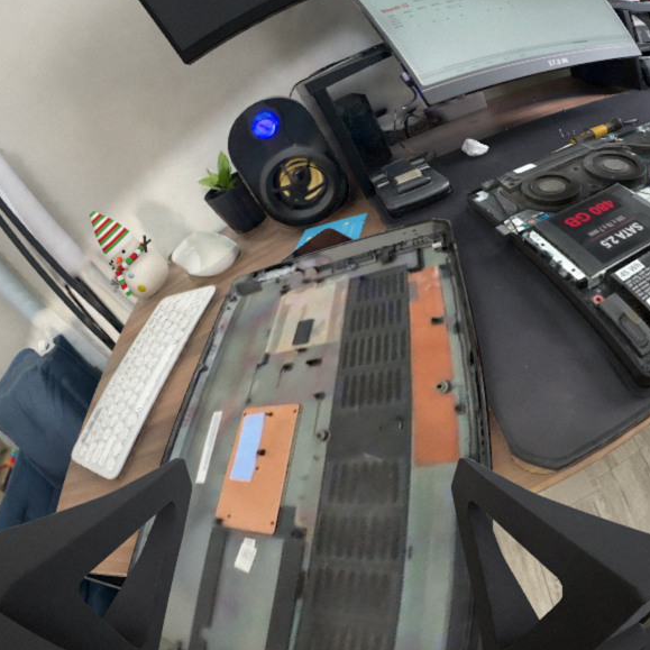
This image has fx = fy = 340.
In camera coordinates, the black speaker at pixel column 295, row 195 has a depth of 426 millimeters.
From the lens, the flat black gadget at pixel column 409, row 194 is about 344 millimeters away.
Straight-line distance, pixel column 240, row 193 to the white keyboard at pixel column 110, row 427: 400 millimeters.
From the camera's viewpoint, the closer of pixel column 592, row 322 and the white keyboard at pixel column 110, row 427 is pixel column 592, row 322.
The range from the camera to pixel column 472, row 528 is 83 millimeters.
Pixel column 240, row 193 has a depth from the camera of 520 millimeters.
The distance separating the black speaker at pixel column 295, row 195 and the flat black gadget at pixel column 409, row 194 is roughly 156 millimeters.
